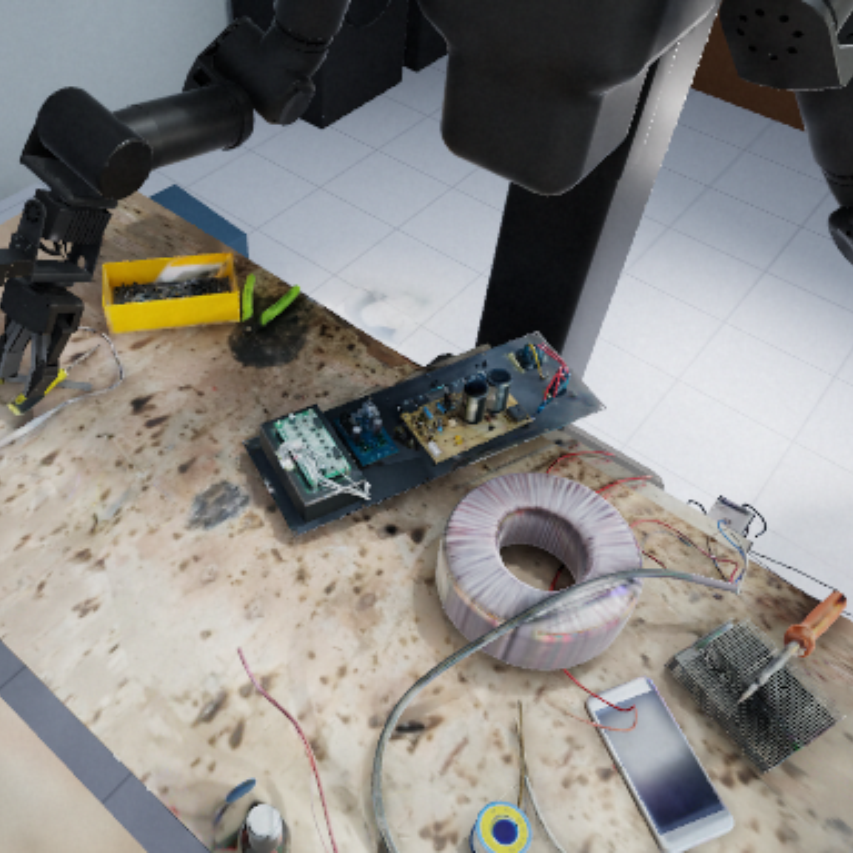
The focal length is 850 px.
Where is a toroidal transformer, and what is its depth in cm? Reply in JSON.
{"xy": [483, 583], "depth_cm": 85.6}
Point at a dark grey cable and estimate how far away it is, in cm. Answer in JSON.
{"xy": [611, 576], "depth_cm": 84.4}
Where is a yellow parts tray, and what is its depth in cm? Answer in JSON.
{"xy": [116, 318], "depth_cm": 115.1}
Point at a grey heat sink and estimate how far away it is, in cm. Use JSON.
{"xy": [707, 674], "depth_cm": 84.2}
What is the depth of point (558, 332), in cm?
129.5
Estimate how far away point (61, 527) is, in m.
0.983
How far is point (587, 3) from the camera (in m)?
0.744
